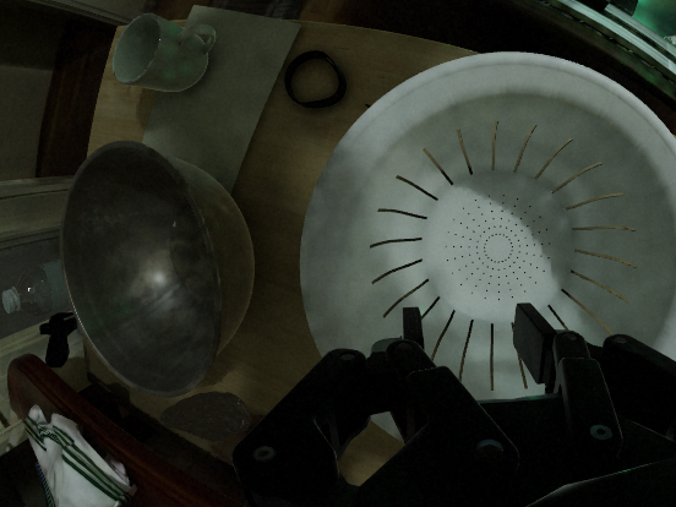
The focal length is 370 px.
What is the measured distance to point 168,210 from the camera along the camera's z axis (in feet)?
1.45

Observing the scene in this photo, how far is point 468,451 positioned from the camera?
6.2cm

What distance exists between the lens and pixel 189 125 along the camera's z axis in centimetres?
42.2

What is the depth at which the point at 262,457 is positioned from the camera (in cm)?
7.1

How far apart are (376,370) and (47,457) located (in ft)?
1.97

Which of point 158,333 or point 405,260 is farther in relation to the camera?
point 158,333

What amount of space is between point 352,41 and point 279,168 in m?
0.16

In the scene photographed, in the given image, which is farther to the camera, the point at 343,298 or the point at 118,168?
the point at 118,168

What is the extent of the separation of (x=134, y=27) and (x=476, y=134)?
0.38 m

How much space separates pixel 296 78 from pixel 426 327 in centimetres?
28.9

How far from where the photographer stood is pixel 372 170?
0.22 meters

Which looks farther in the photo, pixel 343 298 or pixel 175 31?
pixel 175 31

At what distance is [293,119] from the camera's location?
380 millimetres

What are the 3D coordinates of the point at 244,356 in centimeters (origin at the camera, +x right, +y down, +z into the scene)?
(-12.2, 13.0, 45.3)

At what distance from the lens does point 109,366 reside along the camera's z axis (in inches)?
14.11

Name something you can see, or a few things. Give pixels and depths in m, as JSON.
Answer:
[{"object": "white colander", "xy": [525, 235], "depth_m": 0.315}, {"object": "pale green mug", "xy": [175, 48], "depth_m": 0.330}, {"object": "bowl", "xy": [176, 321], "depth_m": 0.444}, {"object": "black band", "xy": [341, 87], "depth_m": 0.345}]

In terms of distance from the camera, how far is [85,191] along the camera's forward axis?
1.141 ft

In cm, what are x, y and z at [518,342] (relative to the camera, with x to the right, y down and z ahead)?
(8.0, 3.9, 14.7)
